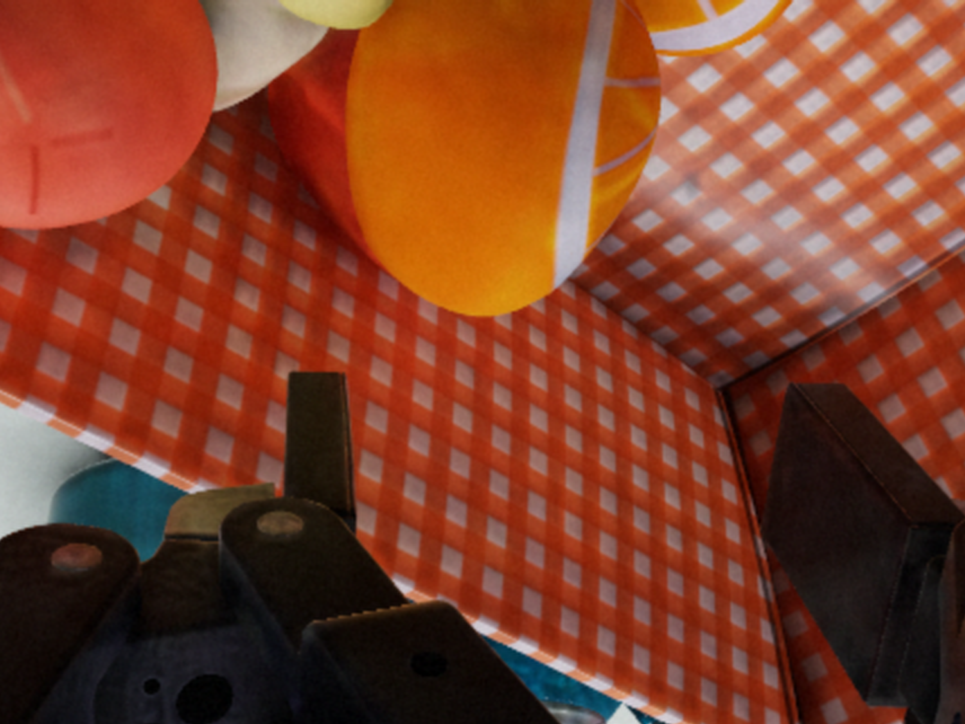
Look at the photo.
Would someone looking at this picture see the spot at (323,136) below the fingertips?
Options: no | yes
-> no
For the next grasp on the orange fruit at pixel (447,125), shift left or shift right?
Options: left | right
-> left
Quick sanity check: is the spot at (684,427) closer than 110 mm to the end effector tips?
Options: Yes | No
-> No
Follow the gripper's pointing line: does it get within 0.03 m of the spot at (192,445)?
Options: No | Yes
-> No
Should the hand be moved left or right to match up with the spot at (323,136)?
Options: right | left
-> left
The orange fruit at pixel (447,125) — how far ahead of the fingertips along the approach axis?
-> 25 mm
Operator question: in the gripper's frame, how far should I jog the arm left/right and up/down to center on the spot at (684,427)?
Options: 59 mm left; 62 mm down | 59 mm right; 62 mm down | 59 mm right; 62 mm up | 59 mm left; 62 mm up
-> 59 mm right; 62 mm down
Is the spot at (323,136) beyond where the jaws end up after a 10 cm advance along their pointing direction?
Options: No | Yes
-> No
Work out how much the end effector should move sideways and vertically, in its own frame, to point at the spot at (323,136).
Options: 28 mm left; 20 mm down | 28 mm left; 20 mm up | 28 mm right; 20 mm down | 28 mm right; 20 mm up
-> 28 mm left; 20 mm up
